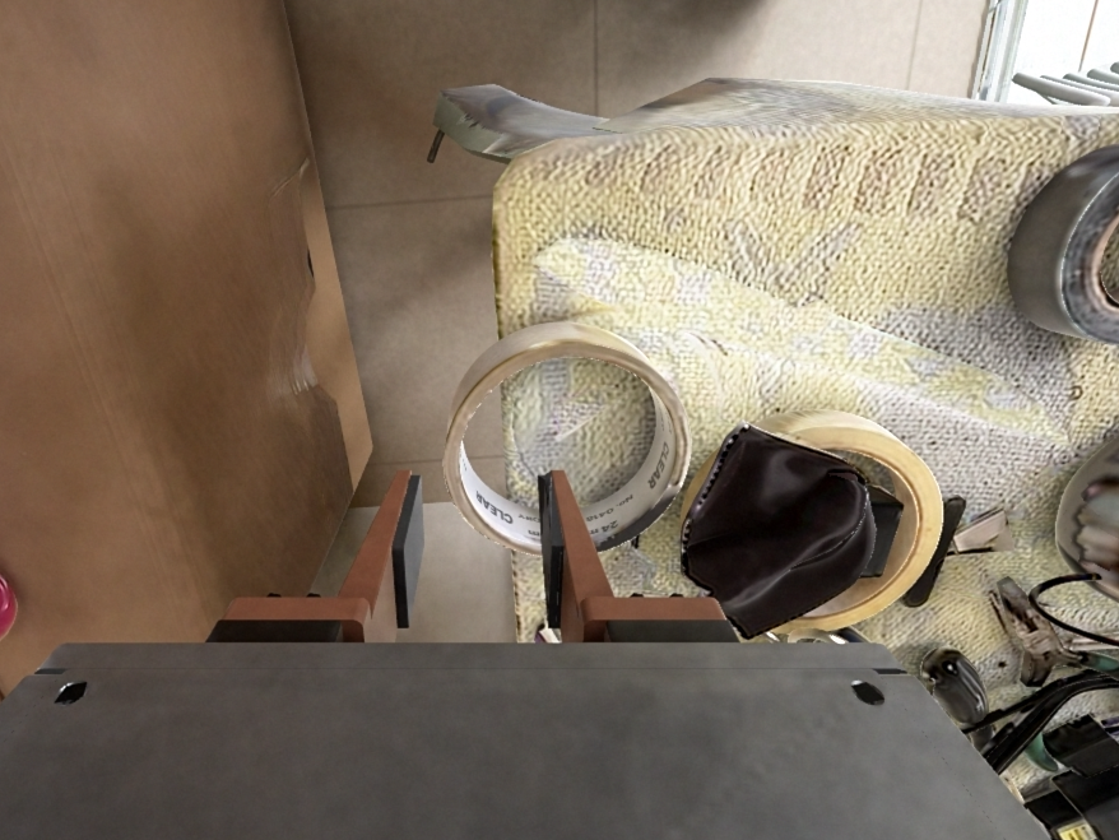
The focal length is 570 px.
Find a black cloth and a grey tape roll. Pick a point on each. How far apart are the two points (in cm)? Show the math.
Black cloth: pixel (747, 527), depth ≈ 22.8 cm
Grey tape roll: pixel (1103, 194), depth ≈ 18.9 cm
Difference across the image ≈ 15.7 cm
Depth difference = 22.8 - 18.9 = 3.9 cm
Total distance = √(difference across the image² + depth difference²) = √(15.7² + 3.9²) = 16.2 cm
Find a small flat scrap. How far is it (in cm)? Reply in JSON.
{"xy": [985, 538], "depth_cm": 26.0}
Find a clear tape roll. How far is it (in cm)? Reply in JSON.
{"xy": [502, 521], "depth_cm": 23.4}
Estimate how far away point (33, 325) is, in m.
0.385
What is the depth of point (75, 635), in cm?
47.8
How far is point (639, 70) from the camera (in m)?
0.916
